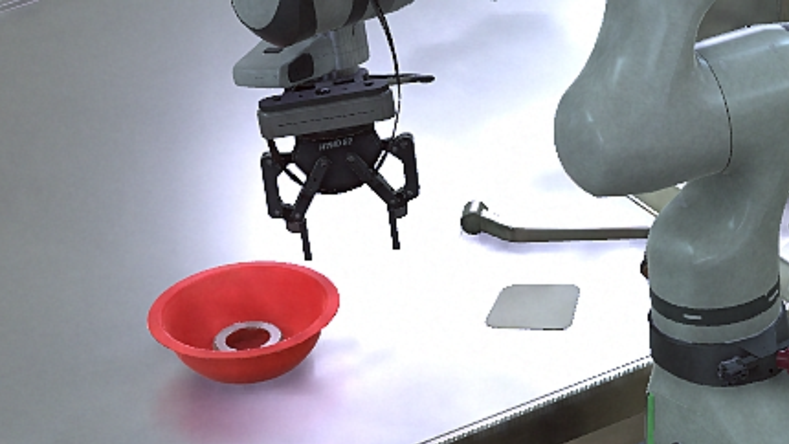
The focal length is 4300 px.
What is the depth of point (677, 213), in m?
3.608
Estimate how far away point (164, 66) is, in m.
4.540
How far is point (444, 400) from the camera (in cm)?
388.4
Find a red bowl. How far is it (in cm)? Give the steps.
Location: (224, 288)
Opposite edges: (152, 334), (337, 311)
Apparent span = √((337 - 152)² + (334 - 311)²) = 186 px
Actual span ≈ 17.1 cm
Distance = focal length · actual span / apparent span = 4300 · 17.1 / 186 = 395.3 cm
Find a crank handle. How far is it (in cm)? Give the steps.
Location: (485, 222)
Opposite edges: (462, 216), (622, 240)
Apparent span = √((622 - 462)² + (240 - 216)²) = 162 px
Actual span ≈ 15.9 cm
Distance = focal length · actual span / apparent span = 4300 · 15.9 / 162 = 422.0 cm
